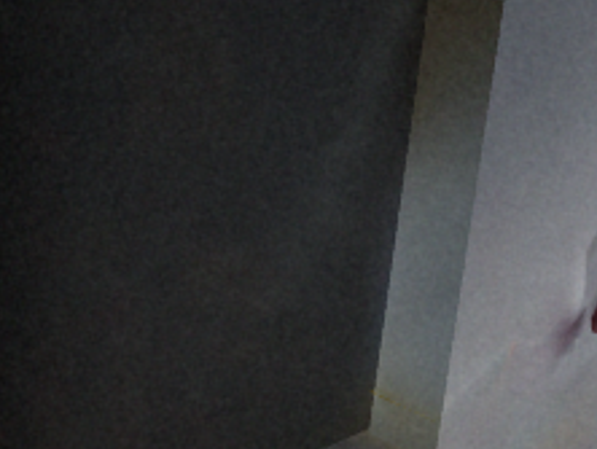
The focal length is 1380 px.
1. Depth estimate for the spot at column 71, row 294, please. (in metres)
1.24 m.
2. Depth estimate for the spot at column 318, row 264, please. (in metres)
1.49 m.
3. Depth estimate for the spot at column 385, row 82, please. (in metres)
1.49 m.
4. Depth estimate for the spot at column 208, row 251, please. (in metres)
1.35 m.
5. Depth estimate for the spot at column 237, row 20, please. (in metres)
1.29 m.
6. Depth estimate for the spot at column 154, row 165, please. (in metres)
1.27 m.
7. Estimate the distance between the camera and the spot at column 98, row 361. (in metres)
1.28 m.
